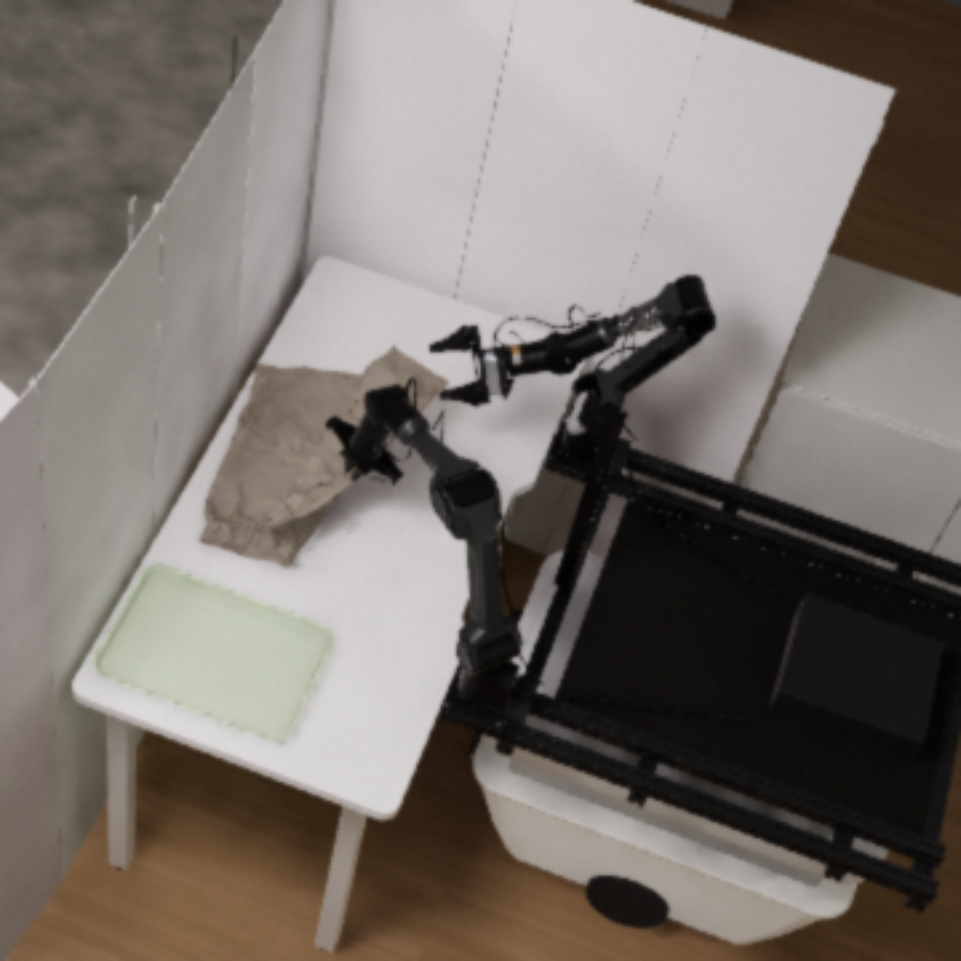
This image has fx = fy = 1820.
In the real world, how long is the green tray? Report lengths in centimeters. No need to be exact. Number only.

37

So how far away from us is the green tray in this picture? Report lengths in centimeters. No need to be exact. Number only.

321

